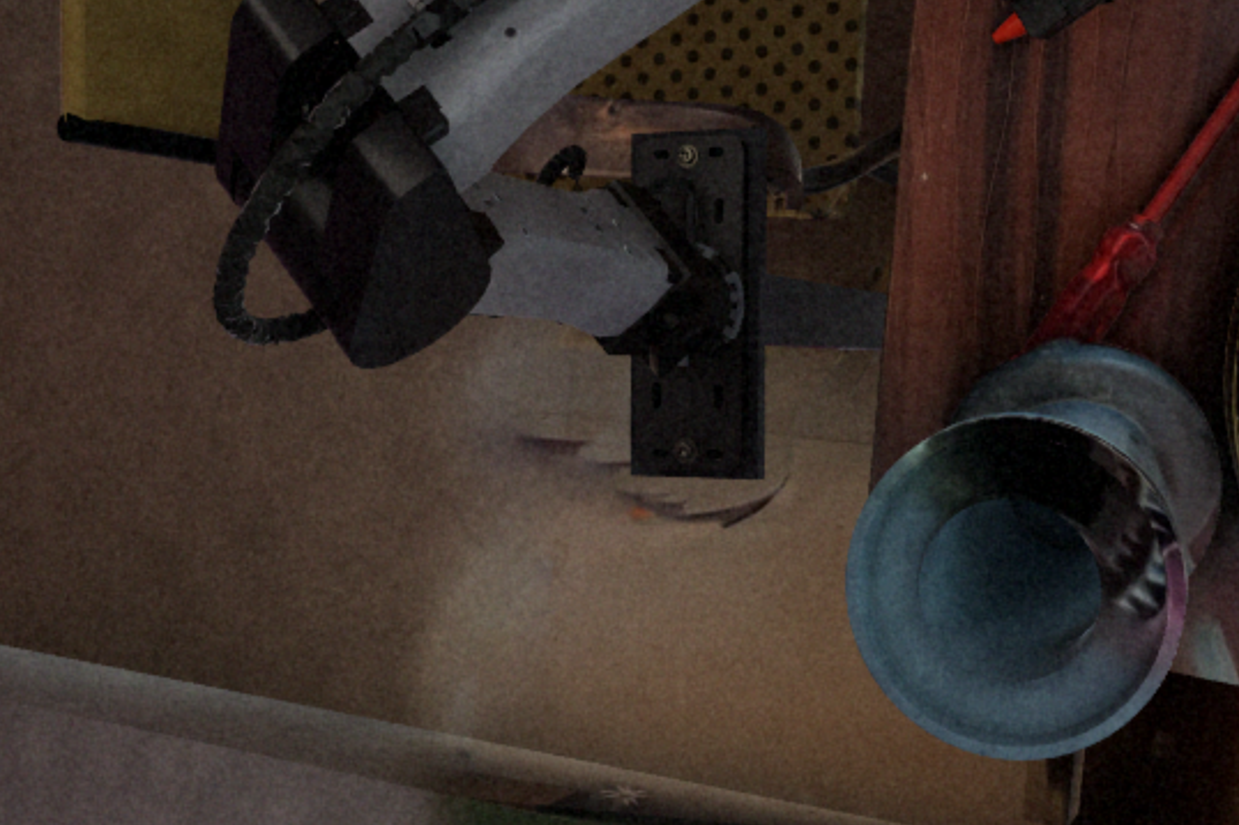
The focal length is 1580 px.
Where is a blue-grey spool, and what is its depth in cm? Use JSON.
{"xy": [1083, 547], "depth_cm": 85.7}
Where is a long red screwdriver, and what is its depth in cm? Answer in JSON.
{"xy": [1095, 291], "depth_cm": 84.0}
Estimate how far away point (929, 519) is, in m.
0.706
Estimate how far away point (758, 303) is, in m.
0.940
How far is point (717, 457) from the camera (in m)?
0.953
